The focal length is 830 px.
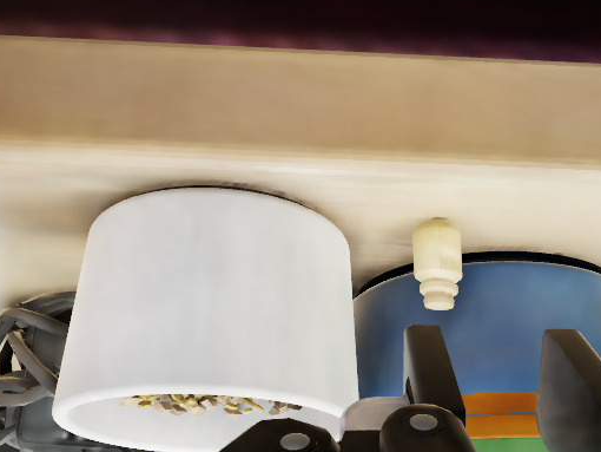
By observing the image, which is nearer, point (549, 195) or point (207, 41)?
point (549, 195)

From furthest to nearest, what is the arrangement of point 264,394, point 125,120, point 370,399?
point 125,120 > point 264,394 > point 370,399

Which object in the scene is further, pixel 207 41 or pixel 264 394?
pixel 207 41

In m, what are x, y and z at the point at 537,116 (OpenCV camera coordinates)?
(0.063, -0.029, 0.216)

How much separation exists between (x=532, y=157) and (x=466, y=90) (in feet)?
0.084

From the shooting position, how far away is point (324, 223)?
0.736ft

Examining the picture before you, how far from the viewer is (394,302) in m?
0.252

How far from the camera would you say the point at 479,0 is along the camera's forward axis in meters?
0.255

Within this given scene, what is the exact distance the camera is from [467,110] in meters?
0.216

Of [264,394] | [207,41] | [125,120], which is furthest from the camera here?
[207,41]

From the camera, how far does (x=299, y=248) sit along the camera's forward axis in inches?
8.38

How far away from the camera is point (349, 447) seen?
12.1cm

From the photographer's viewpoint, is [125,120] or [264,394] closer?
[264,394]

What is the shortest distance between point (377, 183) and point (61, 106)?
8.3 cm

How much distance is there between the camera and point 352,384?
21.4cm

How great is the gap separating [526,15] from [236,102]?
100 millimetres

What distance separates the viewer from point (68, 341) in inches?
8.45

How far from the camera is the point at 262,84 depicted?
217 mm

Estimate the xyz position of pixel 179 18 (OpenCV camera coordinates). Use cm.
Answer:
(-3.6, -6.2, 24.8)

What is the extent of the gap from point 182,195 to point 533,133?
0.092 metres

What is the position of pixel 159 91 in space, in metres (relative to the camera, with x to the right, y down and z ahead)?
(-0.037, -0.035, 0.215)

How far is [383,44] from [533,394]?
0.359ft
